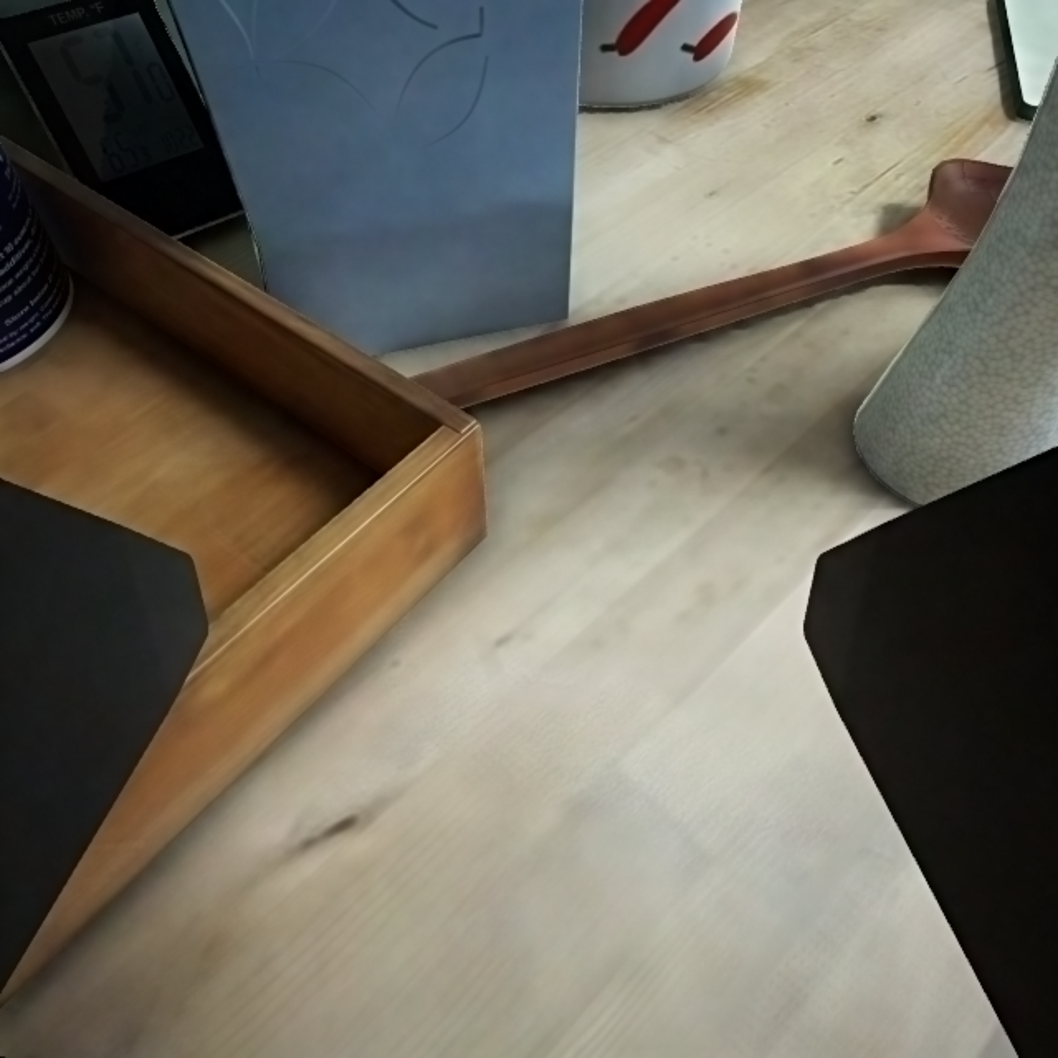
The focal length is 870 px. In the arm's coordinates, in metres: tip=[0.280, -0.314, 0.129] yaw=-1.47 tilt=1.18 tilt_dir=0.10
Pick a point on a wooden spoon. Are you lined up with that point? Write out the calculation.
Wooden spoon: pixel (939, 232)
Where the gripper would land if lowered straight down: (516, 881)
Offset right in the image ≈ 0.165 m
Offset up in the image ≈ 0.240 m
Image right, in the arm's axes = (cos(yaw), sin(yaw)) = (cos(-1.47), sin(-1.47)) = (0.101, -0.995)
Image up, in the arm's axes = (-sin(yaw), cos(yaw)) = (0.995, 0.101)
Move = offset right × image right + offset up × image up = 0.165 × (0.101, -0.995) + 0.240 × (0.995, 0.101) = (0.255, -0.140) m
Goal = tip + move = (0.280, -0.314) + (0.255, -0.140) = (0.535, -0.454) m
Length of the move = √(0.255² + (-0.140)²) = 0.291 m
Lined up (within 0.02 m)? 0.291 ≥ 0.02, so no
